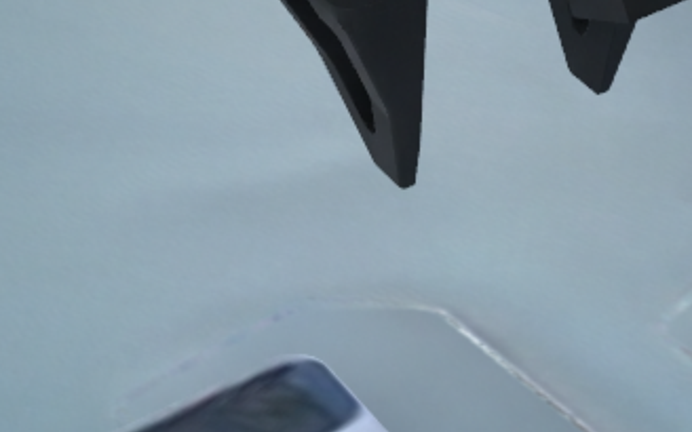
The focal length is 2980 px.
Q: quick q: the spot at (205, 393) under 40 centimetres from the cam?
A: no
Q: How far does the camera sit from the spot at (243, 382) in cm?
A: 75.7
Q: Is the spot at (220, 424) nearer the camera than the spot at (416, 7) is?
A: no
Q: What is the distance between the camera and the spot at (591, 1) in cm?
A: 58.7
Q: Based on this photo, what's the distance between the spot at (243, 382) and the spot at (416, 7) in cm?
A: 15.1
